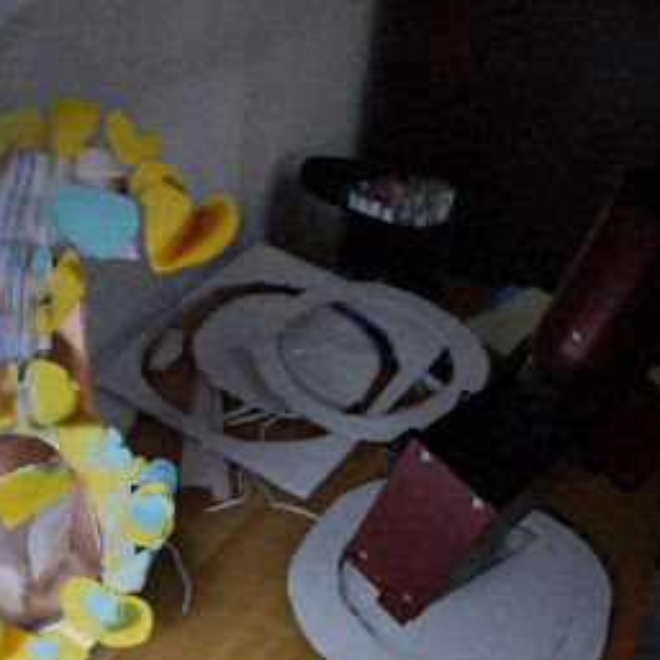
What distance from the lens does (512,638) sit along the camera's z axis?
0.631 metres

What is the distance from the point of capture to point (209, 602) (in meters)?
0.633

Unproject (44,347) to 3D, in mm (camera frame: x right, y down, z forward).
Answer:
(-186, 12, 531)

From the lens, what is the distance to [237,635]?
60.8cm

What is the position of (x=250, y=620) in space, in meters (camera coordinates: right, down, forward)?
(-0.061, 0.224, 0.623)

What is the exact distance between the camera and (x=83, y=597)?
518 mm

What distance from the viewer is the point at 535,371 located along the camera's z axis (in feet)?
1.142

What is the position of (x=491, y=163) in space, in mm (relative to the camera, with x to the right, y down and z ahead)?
(246, -253, 1250)

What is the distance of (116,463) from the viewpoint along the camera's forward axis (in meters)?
0.525

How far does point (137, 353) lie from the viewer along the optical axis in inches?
35.15

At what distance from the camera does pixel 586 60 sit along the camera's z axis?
112.3 centimetres

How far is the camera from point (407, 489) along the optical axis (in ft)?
1.073
